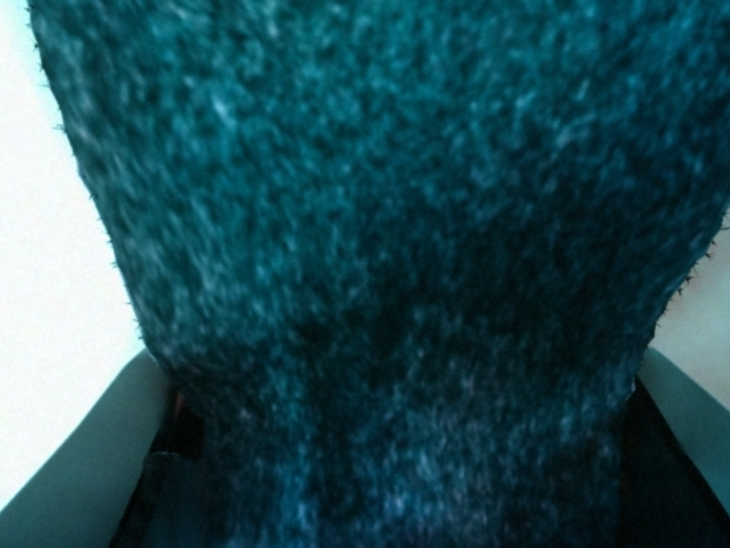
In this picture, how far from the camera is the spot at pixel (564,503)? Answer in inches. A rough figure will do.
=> 3 in
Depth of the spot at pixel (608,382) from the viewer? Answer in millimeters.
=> 75 mm
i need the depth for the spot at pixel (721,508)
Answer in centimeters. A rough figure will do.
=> 6 cm
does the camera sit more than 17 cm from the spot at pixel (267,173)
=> No
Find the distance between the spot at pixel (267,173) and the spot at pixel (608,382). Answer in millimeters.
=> 30 mm
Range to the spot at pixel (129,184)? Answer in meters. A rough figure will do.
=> 0.07 m
